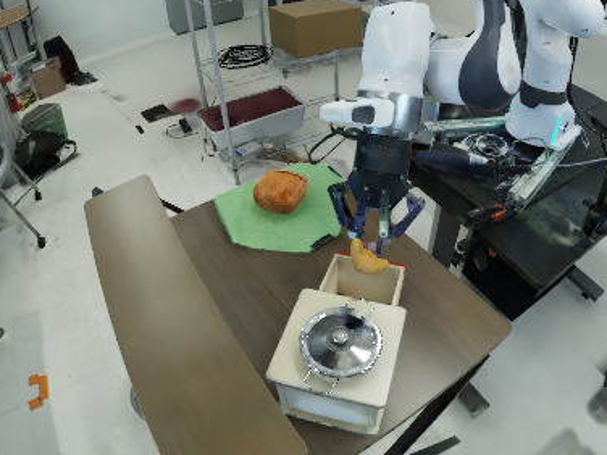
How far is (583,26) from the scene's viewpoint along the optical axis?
22.84 inches

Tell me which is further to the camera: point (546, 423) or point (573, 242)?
point (546, 423)

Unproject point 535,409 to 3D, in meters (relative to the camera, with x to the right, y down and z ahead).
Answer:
(0.769, 0.622, 1.122)

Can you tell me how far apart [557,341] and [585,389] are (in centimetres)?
22.6

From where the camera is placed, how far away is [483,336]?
60.1 centimetres

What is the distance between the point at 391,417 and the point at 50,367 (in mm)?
1469

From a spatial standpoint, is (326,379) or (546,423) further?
(546,423)

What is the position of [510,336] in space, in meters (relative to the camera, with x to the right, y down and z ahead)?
(0.767, 0.412, 1.342)

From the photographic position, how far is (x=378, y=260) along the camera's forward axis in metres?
0.53

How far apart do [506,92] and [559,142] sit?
0.54 metres

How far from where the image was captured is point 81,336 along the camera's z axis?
1.49 meters

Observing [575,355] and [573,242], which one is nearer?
[573,242]

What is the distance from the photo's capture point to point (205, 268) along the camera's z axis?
762 millimetres

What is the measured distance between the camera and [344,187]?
55.0 cm

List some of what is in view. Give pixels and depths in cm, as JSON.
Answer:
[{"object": "orange plush toy", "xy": [362, 255], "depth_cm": 53.6}, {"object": "orange rounded block", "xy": [278, 184], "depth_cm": 82.9}, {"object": "silver round cookware", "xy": [355, 333], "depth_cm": 47.4}, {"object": "silver pot", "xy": [339, 381], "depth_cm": 45.0}]

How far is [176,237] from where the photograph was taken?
63.9cm

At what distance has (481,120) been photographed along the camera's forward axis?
95.0cm

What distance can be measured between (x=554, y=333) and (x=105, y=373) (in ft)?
5.65
